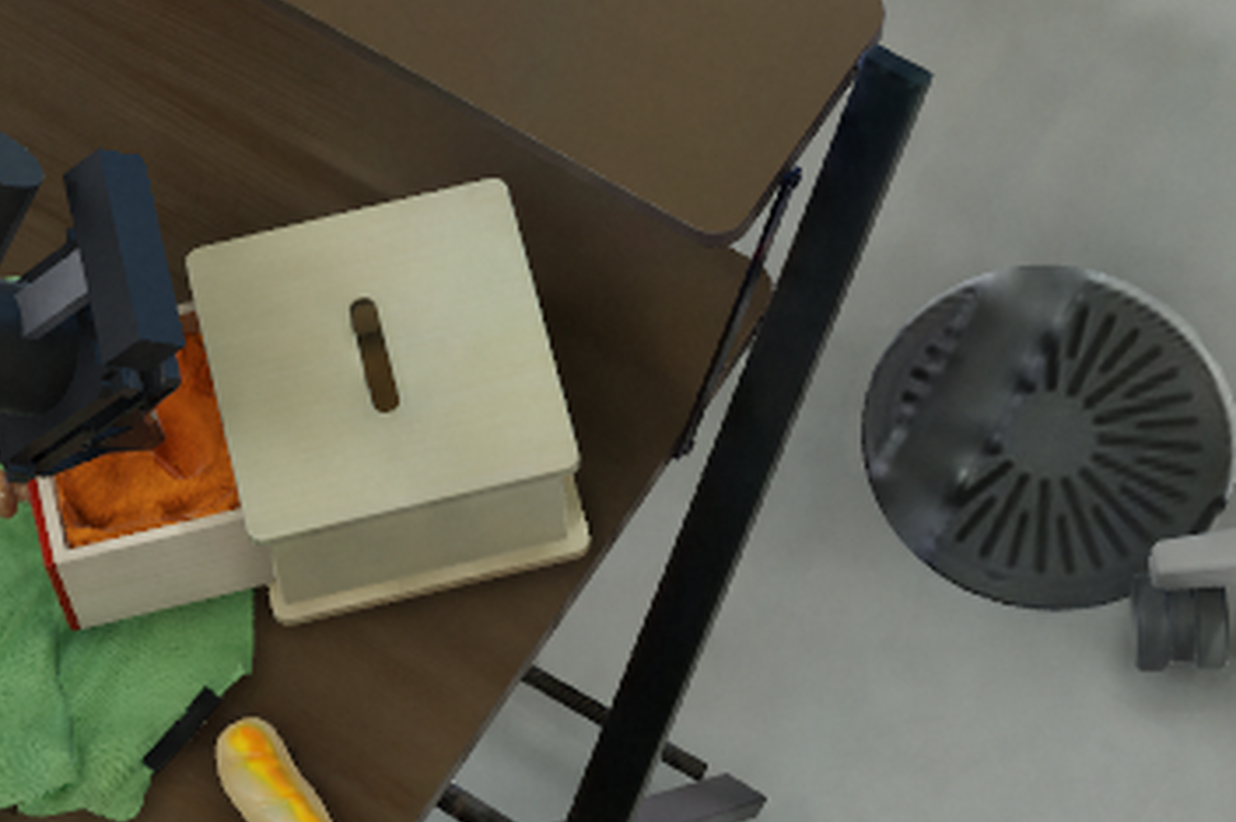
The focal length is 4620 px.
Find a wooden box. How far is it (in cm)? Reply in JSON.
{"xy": [362, 393], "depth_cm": 207.9}
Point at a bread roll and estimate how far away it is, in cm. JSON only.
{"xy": [278, 802], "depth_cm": 208.8}
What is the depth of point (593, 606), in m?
2.88
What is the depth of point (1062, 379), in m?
2.90
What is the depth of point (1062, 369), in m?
2.91
